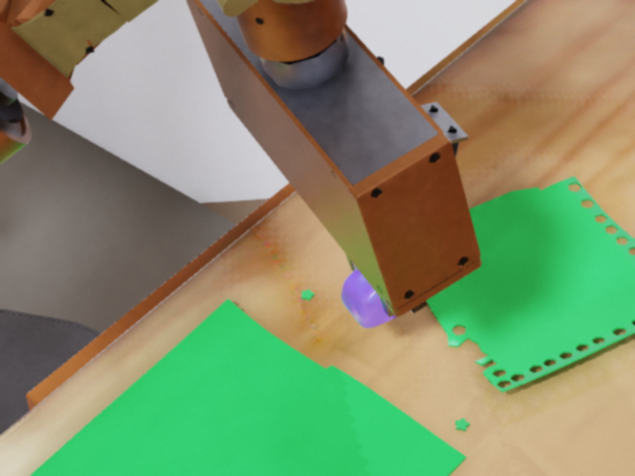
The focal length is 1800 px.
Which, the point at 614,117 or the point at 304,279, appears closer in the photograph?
the point at 304,279

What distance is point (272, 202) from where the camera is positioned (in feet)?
3.394

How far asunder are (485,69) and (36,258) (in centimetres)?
108.6

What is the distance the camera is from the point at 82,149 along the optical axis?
2.181 m

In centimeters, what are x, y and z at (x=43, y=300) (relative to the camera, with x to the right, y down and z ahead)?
(-30.7, 7.0, 201.5)

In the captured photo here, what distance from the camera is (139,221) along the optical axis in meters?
2.091

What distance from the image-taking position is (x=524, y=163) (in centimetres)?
101.2

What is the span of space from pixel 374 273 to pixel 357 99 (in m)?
0.073

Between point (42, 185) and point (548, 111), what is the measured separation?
3.920 ft

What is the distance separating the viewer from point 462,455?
87.4 centimetres

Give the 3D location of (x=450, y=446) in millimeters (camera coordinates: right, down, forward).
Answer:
(65, 102, 878)

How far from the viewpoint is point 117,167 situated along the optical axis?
7.075 feet

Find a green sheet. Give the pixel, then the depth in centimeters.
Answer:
[566,302], 93.5 centimeters

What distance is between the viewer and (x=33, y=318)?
1545 millimetres

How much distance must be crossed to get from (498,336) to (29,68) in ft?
1.214

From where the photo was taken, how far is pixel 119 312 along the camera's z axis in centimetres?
199.6

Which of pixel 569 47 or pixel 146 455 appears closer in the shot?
pixel 146 455

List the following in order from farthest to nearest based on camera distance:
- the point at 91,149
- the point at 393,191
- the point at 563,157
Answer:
the point at 91,149 > the point at 563,157 > the point at 393,191
